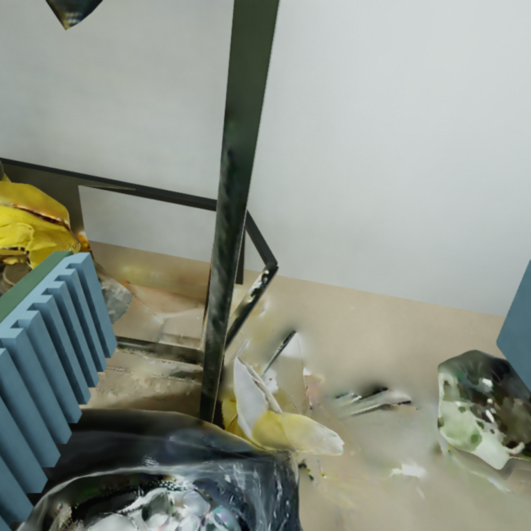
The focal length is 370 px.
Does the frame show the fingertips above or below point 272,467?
In the frame, the fingertips are above point 272,467.
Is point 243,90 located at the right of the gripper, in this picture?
No.
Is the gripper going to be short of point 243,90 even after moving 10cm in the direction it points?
Yes.
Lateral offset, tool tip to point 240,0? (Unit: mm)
Lining my fingers up with point 240,0 takes a sideways move of 26mm left.
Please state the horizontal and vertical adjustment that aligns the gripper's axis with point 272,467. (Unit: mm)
To line the gripper up with point 272,467 in its own frame, it should move 9mm left and 393mm down.
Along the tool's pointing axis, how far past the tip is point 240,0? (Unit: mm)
Along the tool axis, point 240,0 sits beyond the tool tip by 200mm.
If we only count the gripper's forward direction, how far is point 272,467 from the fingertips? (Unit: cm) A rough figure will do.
The forward distance from the fingertips along the gripper's pointing direction to point 272,467 is 19cm.
